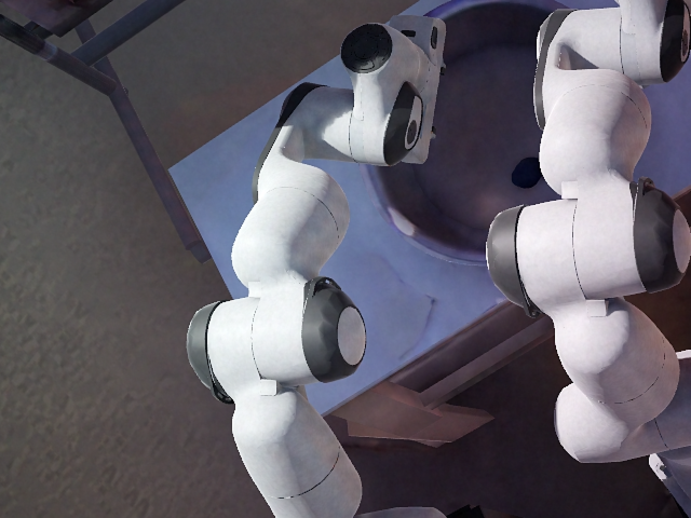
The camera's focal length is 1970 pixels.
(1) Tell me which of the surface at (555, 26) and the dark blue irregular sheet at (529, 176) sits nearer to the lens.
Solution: the surface at (555, 26)
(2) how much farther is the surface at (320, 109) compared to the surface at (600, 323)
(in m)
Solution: 0.47 metres
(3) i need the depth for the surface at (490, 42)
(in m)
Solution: 2.87 metres
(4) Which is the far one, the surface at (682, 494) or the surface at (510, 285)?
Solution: the surface at (682, 494)
